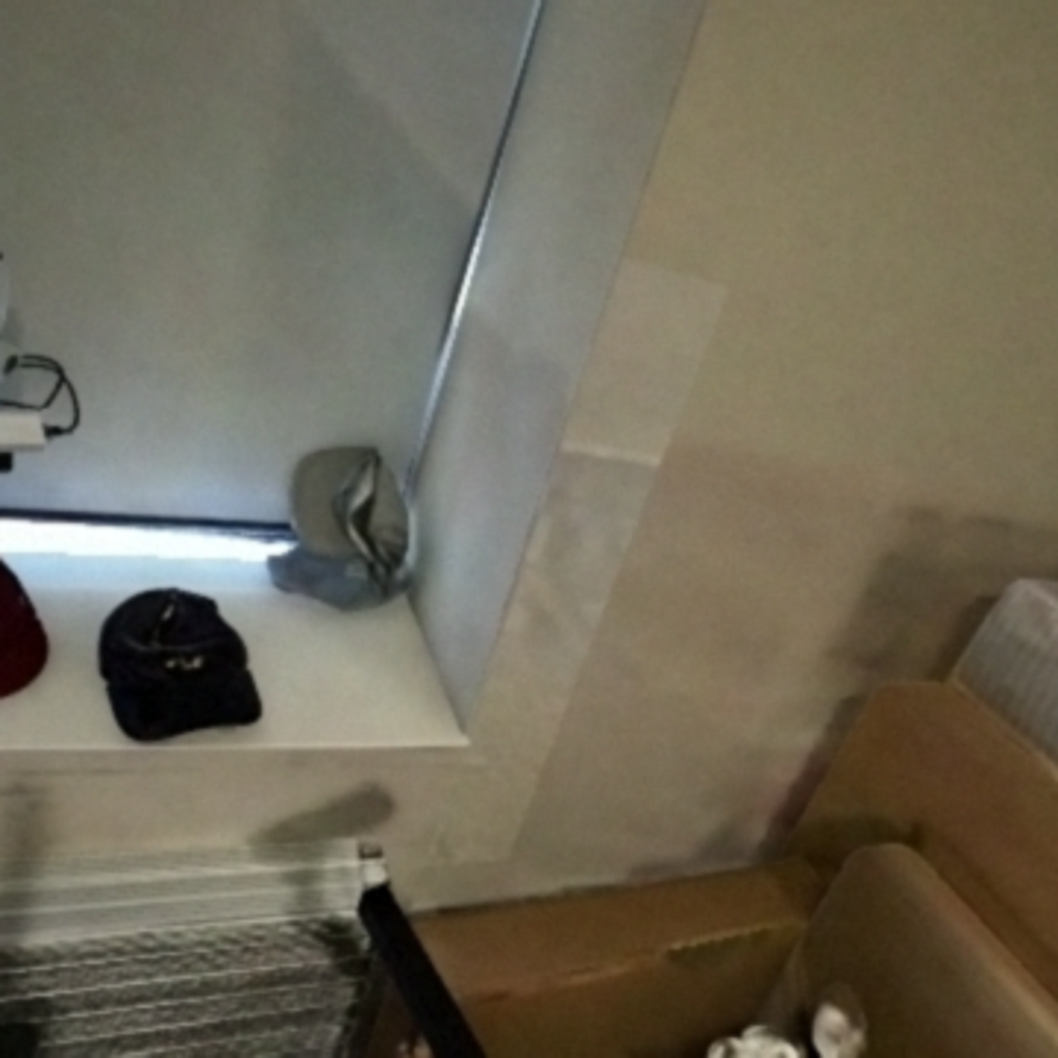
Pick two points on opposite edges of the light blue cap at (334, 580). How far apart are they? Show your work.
Actual span ≈ 20.9 cm
Opposite edges: (268, 569), (404, 593)
Span in pixels = √((404 − 268)² + (593 − 569)²) = 138 px
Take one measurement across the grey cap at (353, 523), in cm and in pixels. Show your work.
Actual span ≈ 19.1 cm
Opposite edges: (291, 523), (408, 523)
Span in pixels = 408 − 291 = 117 px
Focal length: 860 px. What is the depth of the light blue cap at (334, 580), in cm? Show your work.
Distance = focal length × actual span ÷ span in pixels = 860 × 20.9 ÷ 138 = 130.2 cm
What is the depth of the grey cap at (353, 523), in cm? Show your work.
Distance = focal length × actual span ÷ span in pixels = 860 × 19.1 ÷ 117 = 140.4 cm
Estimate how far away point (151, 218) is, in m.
1.091
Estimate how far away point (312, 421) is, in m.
1.331
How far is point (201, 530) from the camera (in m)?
1.328
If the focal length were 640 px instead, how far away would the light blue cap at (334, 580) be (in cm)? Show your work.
Distance = focal length × actual span ÷ span in pixels = 640 × 20.9 ÷ 138 = 96.9 cm
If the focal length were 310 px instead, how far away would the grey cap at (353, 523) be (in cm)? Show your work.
Distance = focal length × actual span ÷ span in pixels = 310 × 19.1 ÷ 117 = 50.6 cm
